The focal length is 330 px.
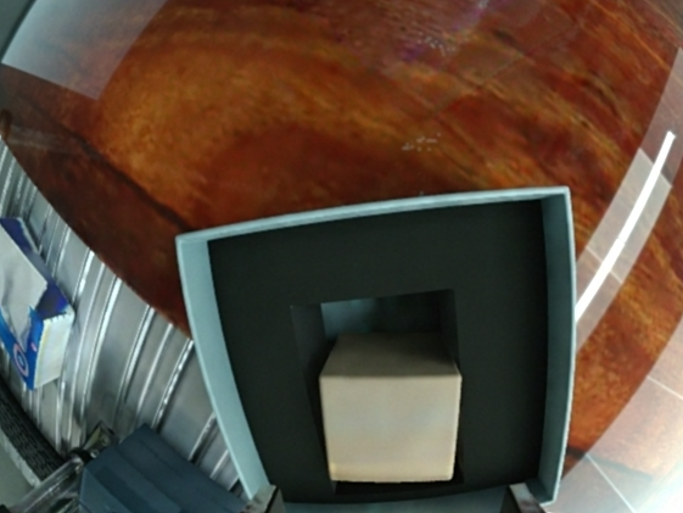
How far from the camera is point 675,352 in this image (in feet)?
0.49

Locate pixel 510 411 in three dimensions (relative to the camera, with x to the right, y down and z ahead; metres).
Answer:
(0.073, 0.069, 0.120)

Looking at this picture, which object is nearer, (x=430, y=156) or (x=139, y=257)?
(x=430, y=156)

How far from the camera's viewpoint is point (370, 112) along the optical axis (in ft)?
0.57

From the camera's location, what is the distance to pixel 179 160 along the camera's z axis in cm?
19.3

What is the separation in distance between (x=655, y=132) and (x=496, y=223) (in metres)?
0.18

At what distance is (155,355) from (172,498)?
10.7 cm

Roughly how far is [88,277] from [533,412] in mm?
314

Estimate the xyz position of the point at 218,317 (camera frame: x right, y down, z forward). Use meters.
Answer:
(-0.054, 0.026, 0.136)

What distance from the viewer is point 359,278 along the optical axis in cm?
12.5

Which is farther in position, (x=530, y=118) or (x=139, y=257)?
(x=139, y=257)

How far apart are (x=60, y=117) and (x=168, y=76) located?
143mm

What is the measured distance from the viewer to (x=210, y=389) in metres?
0.12

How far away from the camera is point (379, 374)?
0.401ft

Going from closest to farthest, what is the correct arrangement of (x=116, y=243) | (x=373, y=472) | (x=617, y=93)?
(x=373, y=472) → (x=617, y=93) → (x=116, y=243)

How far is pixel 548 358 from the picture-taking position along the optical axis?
0.381ft

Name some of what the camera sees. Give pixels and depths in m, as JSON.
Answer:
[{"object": "blue tissue pack", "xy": [45, 329], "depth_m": 0.187}, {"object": "dark blue gift box", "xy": [154, 463], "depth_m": 0.188}, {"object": "light brown block", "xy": [371, 438], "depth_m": 0.123}]

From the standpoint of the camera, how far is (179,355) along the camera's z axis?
0.672ft
